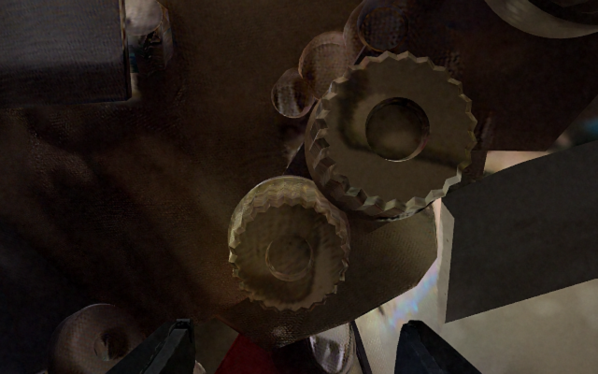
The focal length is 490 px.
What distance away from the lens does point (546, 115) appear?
0.341 ft

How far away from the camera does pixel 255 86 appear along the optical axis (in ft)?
0.49

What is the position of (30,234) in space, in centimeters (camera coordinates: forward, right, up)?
(22.0, -12.0, -2.1)

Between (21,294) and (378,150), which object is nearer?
(378,150)

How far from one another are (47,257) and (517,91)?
0.21 meters

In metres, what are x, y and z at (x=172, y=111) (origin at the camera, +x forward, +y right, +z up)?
(0.162, -0.042, 0.025)

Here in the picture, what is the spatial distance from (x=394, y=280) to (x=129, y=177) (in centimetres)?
11.3

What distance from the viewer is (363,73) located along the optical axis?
77 mm

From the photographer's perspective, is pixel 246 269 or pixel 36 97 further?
pixel 36 97

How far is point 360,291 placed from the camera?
212 mm

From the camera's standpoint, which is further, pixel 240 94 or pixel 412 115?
pixel 240 94

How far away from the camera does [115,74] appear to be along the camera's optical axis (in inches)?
4.88

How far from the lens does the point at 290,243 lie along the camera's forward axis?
10.4 cm

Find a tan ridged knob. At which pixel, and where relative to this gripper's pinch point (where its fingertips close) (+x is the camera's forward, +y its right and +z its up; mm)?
[295,238], offset (8, 0, 20)

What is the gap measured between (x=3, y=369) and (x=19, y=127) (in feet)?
0.32

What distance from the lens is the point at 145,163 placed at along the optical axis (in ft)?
0.58

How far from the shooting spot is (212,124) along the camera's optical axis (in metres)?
0.16

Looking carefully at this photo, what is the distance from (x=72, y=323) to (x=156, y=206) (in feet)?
0.23
